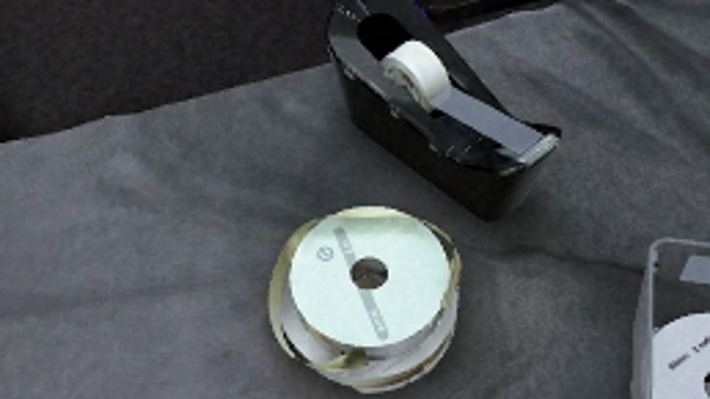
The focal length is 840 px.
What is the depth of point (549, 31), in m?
0.57
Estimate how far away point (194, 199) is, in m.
0.52
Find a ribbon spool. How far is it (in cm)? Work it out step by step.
Location: (405, 301)
Edges: (270, 312), (459, 258)
Apparent span = sqrt((459 - 270)^2 + (312 - 258)^2) = 197 px
True span ≈ 10.4 cm
Depth = focal length * true span / apparent span = 840 * 10.4 / 197 = 44.3 cm
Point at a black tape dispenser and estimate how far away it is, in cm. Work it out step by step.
Location: (471, 138)
Edges: (329, 16), (530, 191)
Apparent span = sqrt((530 - 329)^2 + (191 - 16)^2) = 267 px
True span ≈ 15.8 cm
Depth = focal length * true span / apparent span = 840 * 15.8 / 267 = 49.7 cm
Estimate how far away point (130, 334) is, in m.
0.48
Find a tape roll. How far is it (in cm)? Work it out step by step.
Location: (419, 75)
Edges: (395, 49), (438, 93)
Apparent span = sqrt((438 - 395)^2 + (93 - 49)^2) = 62 px
True span ≈ 3.5 cm
Depth = focal length * true span / apparent span = 840 * 3.5 / 62 = 47.4 cm
